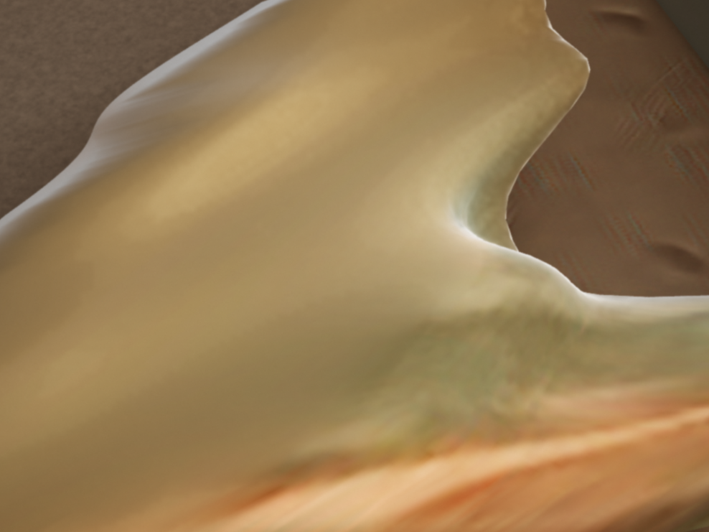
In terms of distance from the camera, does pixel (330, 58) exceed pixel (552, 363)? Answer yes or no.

Yes

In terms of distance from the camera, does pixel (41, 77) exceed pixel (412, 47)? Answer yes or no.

Yes

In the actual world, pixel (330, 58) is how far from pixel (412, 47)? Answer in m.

Roughly 0.026 m

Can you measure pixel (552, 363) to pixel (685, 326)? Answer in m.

Roughly 0.039 m

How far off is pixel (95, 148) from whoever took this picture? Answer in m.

Roughly 0.436 m

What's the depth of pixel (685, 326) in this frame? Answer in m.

Roughly 0.381 m

